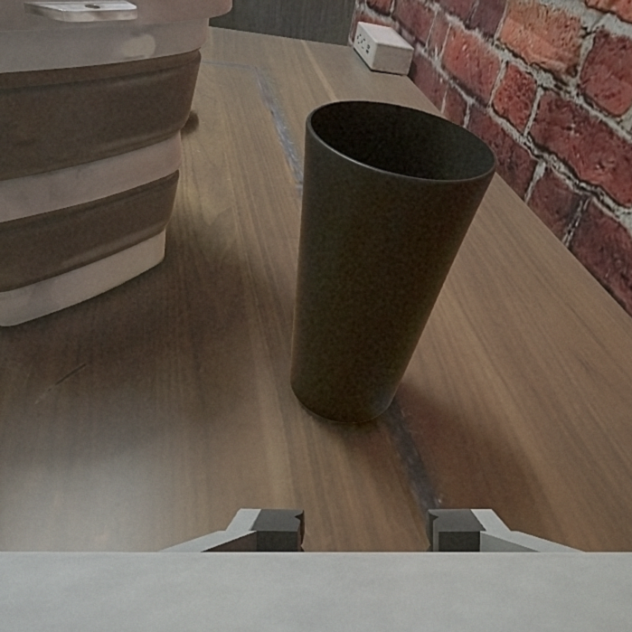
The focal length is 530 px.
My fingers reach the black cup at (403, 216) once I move two centimetres right, ten centimetres up and ten centimetres forward.
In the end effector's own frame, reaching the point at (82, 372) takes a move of seventeen centimetres left, three centimetres up and twenty centimetres forward.
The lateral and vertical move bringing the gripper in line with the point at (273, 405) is five centimetres left and one centimetre up.
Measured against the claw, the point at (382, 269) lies right.
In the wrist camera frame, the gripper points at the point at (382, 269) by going up.
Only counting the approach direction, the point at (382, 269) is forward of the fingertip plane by twelve centimetres.
